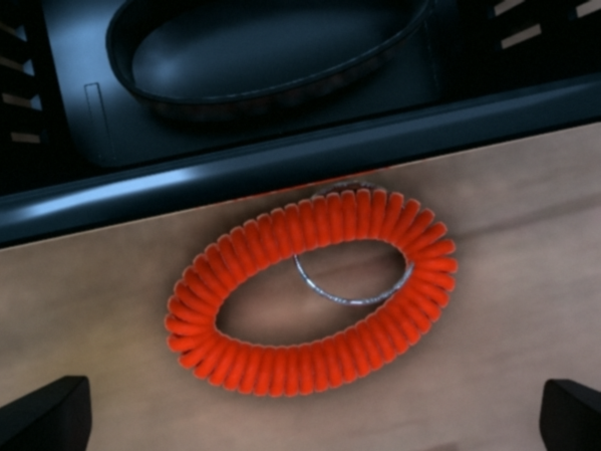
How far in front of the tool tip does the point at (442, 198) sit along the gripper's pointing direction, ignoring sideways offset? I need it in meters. I'd say 0.042 meters.
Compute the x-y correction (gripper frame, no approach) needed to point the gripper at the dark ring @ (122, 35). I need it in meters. It's 0.035 meters to the left and 0.061 meters up in the gripper's frame.
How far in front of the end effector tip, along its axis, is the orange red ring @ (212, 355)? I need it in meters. Approx. 0.023 meters.
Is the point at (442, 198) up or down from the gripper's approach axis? In the gripper's own frame, pointing straight at the point at (442, 198) requires the gripper to move up.
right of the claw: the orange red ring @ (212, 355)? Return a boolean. false
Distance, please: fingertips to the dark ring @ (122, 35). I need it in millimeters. Approximately 77 millimeters.
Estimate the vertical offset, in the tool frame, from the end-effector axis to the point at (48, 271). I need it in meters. For the arm to point straight at the point at (48, 271), its up/down shift in the gripper frame is 0.012 meters up.
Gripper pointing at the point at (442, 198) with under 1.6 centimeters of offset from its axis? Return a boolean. false
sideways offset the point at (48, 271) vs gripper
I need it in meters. Best guess: 0.056 meters to the left.
